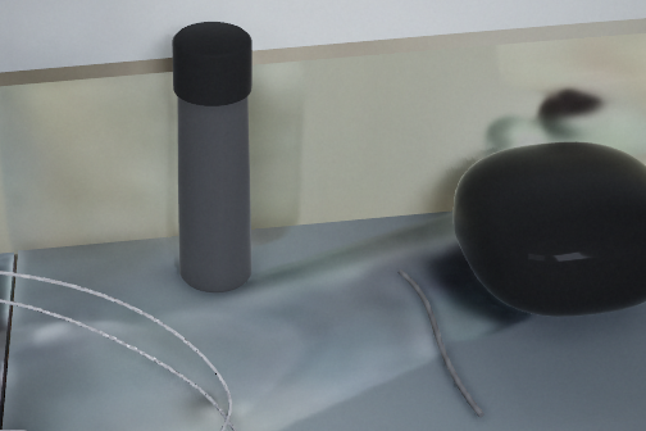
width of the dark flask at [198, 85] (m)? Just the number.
0.07
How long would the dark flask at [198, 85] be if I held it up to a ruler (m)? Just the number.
0.28
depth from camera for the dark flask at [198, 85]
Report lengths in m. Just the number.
1.48
